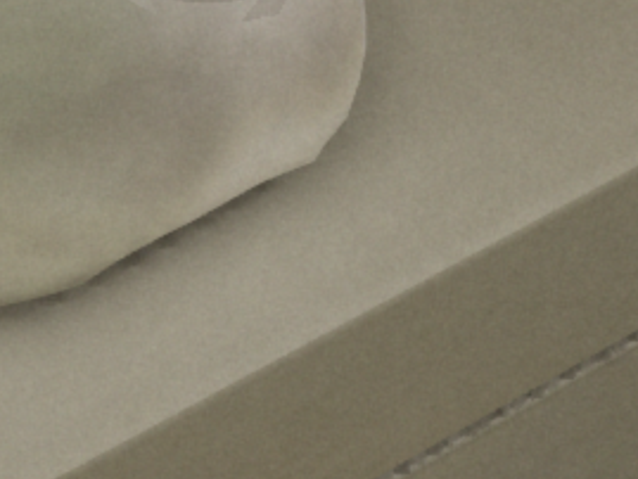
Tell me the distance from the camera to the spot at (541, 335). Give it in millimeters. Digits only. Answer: 252
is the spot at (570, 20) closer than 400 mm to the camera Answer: Yes.
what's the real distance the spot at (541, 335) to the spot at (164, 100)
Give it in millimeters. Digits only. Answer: 88
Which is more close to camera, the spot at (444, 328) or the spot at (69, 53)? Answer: spot at (69, 53)
